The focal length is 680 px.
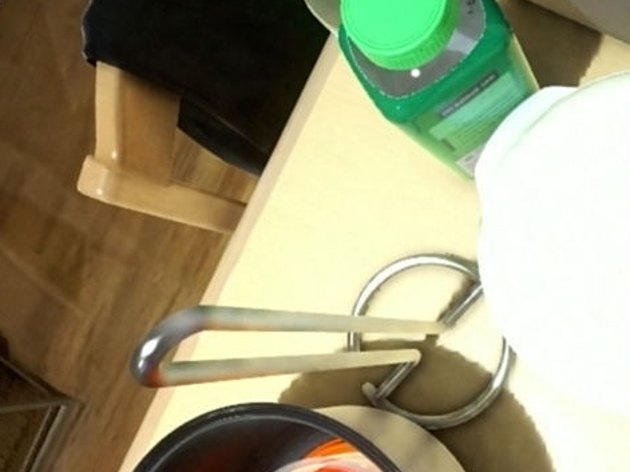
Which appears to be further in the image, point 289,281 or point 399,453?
point 289,281

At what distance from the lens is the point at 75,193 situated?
1788 millimetres

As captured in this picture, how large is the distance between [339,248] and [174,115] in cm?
17.1

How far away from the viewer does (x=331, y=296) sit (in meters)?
0.560

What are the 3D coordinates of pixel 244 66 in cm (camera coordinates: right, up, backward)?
(-5.5, 14.5, -62.9)

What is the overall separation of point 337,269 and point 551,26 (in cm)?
25.3

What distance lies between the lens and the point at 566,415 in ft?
1.498

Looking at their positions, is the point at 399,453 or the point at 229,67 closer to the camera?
the point at 399,453

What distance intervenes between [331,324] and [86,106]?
5.279ft

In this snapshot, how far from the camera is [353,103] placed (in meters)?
0.574

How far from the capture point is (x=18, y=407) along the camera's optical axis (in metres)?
1.584

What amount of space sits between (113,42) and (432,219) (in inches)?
10.49

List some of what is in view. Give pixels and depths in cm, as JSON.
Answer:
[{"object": "metal stand", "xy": [157, 375], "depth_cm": 24.9}, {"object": "wooden chair", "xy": [123, 174], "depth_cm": 55.6}]

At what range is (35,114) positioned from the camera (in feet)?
6.168

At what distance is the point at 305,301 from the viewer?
570 millimetres

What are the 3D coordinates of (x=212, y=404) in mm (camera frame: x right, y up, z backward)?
(-84, -146, -599)

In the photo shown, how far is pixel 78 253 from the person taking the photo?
5.773 feet
